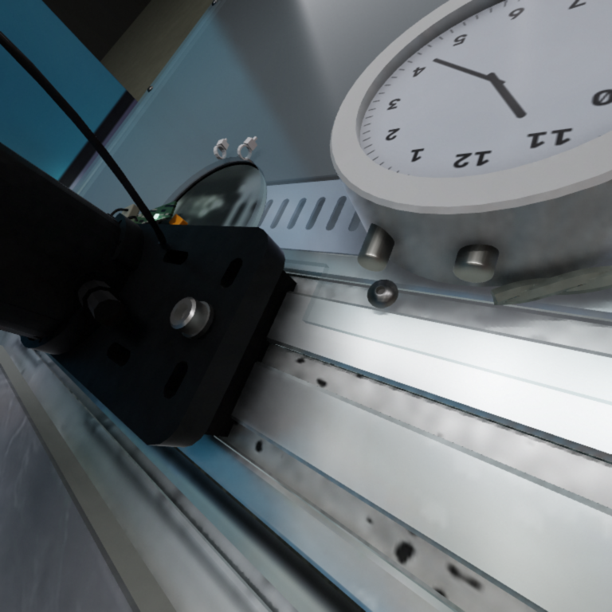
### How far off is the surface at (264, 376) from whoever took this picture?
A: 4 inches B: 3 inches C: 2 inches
A

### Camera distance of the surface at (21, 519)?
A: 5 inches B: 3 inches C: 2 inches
A

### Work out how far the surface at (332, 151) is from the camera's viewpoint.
3 inches

